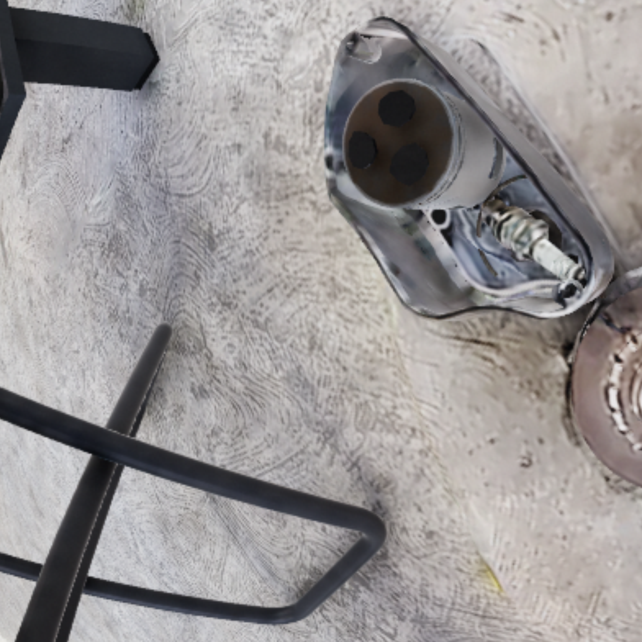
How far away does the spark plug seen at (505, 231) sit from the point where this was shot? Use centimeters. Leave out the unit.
23.5
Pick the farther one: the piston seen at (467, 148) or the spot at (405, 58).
spot at (405, 58)
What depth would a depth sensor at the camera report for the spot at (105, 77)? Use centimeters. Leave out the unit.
40.2
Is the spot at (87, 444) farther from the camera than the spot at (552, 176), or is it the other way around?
spot at (87, 444)
